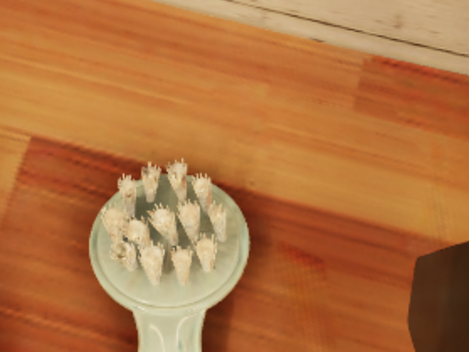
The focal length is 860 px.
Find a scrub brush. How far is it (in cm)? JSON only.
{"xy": [182, 236], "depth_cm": 21.9}
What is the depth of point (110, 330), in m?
0.226
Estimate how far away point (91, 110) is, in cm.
24.3
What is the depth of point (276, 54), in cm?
24.9
